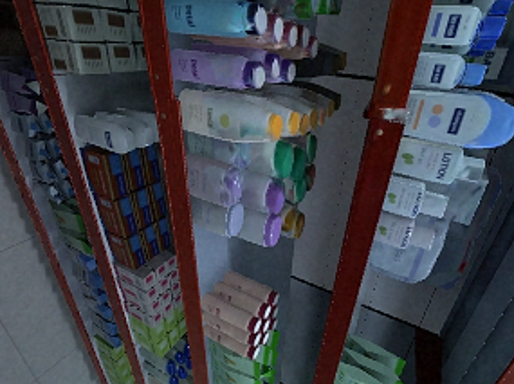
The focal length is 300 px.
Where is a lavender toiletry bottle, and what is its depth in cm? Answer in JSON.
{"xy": [211, 188], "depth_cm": 50.9}
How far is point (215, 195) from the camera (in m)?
0.511
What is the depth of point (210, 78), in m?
0.425
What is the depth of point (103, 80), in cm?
68.6
